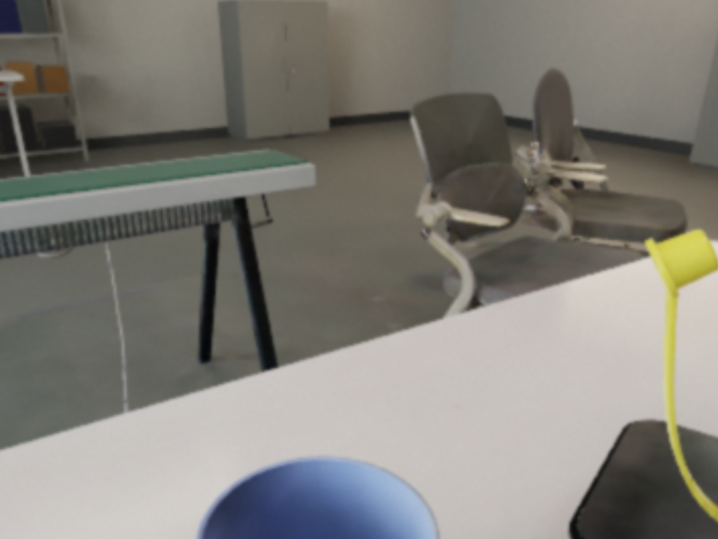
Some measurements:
the spot at (415, 336) distance to camera - 0.583 m
the chair near (460, 192) to the spot at (247, 420) straight line - 1.195 m
the chair near (460, 192) depth from viewpoint - 1.564 m
the spot at (76, 485)–the spot at (116, 175) distance - 1.204 m
depth of the spot at (548, 261) - 1.641 m
the spot at (116, 175)/the spot at (247, 420) closer to camera - the spot at (247, 420)
distance between the spot at (415, 336) and the spot at (450, 196) - 0.973 m
line length the spot at (548, 261) to the spot at (533, 452) - 1.283 m
